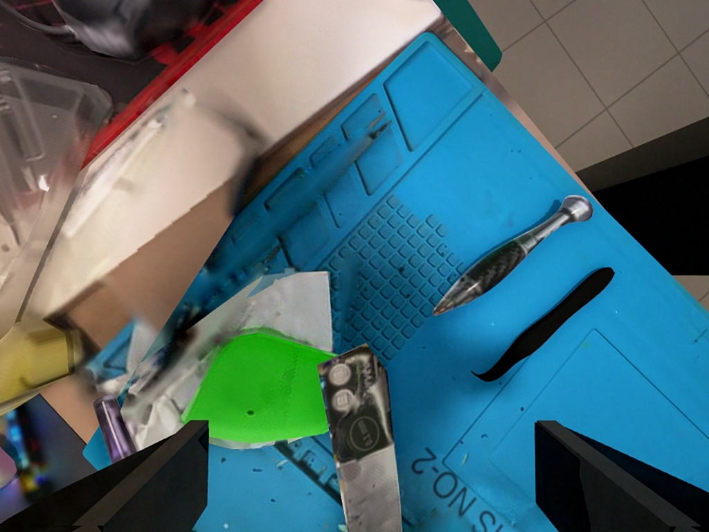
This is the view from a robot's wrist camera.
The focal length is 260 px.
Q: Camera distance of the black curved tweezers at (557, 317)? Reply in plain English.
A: 15.1 cm, roughly.
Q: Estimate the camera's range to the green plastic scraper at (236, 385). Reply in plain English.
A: The depth is 13.2 cm.
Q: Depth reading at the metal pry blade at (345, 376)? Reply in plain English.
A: It's 13.7 cm away.
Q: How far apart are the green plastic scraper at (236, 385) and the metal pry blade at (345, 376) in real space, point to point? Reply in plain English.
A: Straight line: 5.5 cm.
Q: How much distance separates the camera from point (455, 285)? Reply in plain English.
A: I'd say 14.4 cm.
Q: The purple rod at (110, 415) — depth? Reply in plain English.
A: The purple rod at (110, 415) sits about 12.8 cm away.
